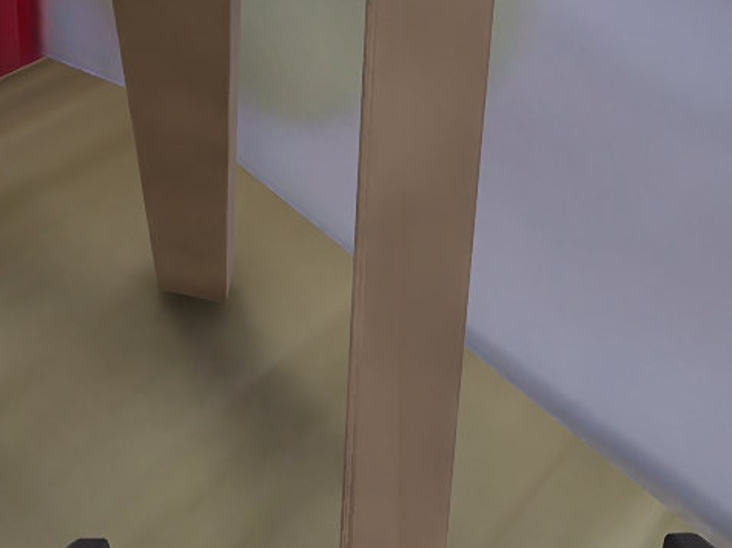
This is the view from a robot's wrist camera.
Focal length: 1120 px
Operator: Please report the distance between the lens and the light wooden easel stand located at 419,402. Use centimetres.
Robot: Approximately 18.1 centimetres
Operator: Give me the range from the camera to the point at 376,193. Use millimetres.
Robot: Approximately 169 millimetres
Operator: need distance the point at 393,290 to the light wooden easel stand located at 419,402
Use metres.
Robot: Approximately 0.020 metres
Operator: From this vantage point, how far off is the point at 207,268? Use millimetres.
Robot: Approximately 327 millimetres
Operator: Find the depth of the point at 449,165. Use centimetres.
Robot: Approximately 16.8 centimetres
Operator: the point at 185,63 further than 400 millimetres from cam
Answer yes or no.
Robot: No
